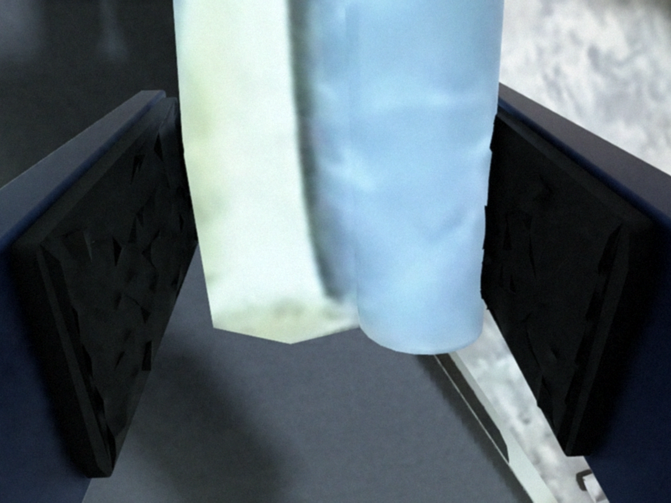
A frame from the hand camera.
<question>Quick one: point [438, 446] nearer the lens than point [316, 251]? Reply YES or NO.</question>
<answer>NO.</answer>
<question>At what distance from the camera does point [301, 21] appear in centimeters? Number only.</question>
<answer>7.6</answer>
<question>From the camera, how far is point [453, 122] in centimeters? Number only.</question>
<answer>6.5</answer>
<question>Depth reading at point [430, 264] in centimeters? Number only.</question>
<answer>7.2</answer>
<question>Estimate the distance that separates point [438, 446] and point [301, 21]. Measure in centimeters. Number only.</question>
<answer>30.9</answer>
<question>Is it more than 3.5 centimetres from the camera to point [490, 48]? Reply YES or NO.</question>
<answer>YES.</answer>
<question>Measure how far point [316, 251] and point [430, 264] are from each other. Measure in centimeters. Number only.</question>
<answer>2.3</answer>
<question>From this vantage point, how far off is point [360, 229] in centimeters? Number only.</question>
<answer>7.8</answer>
